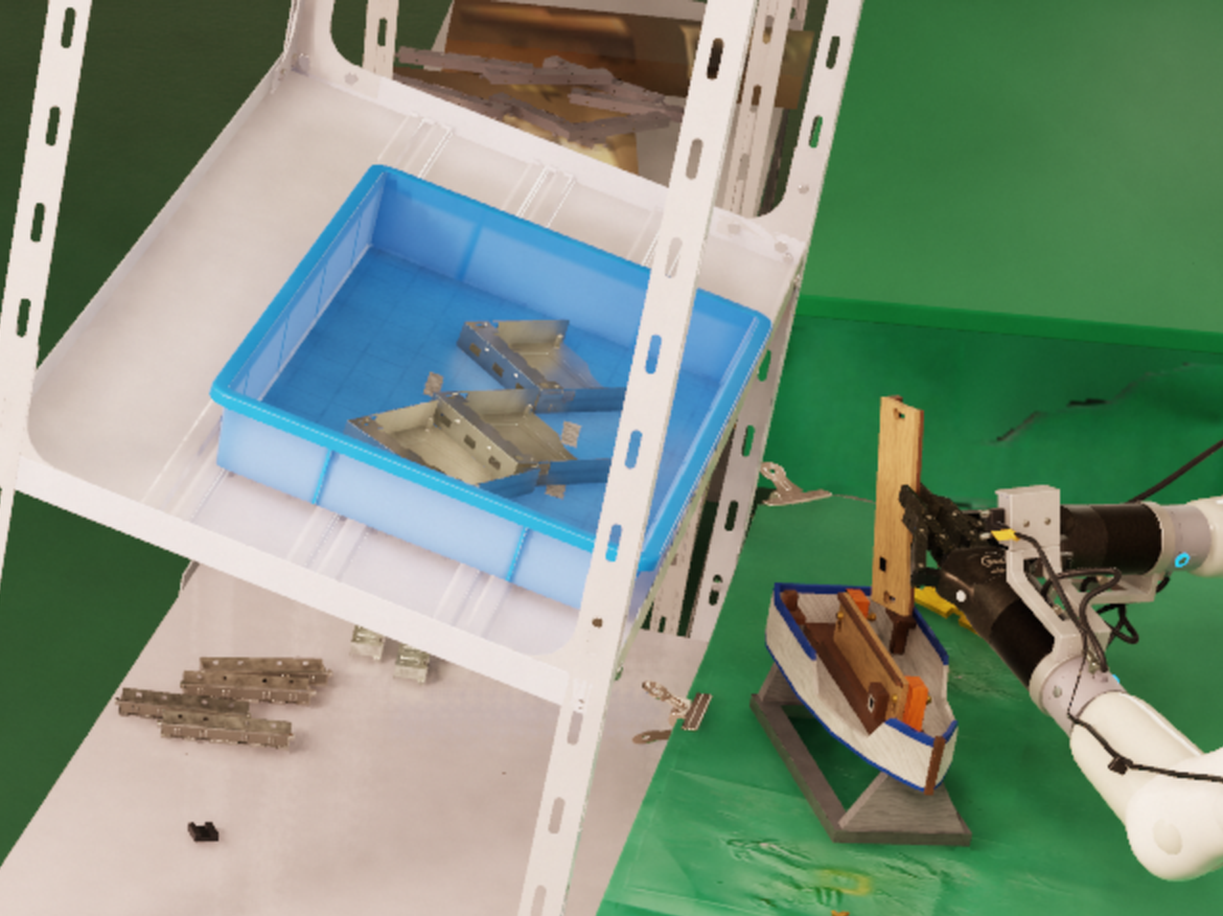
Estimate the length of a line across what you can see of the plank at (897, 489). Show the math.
True size: about 17.5 cm
Edges: (892, 611), (902, 404)
Apparent size = sqrt((902 - 892)^2 + (611 - 404)^2) = 207 px
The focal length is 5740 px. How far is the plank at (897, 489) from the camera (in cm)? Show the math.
Distance = focal length * true size / apparent size = 5740 * 17.5 / 207 = 485.3 cm
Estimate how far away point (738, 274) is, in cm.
509.7
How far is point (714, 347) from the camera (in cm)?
484.2
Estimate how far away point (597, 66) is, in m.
6.583
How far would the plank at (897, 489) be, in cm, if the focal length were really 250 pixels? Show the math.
Distance = focal length * true size / apparent size = 250 * 17.5 / 207 = 21.1 cm
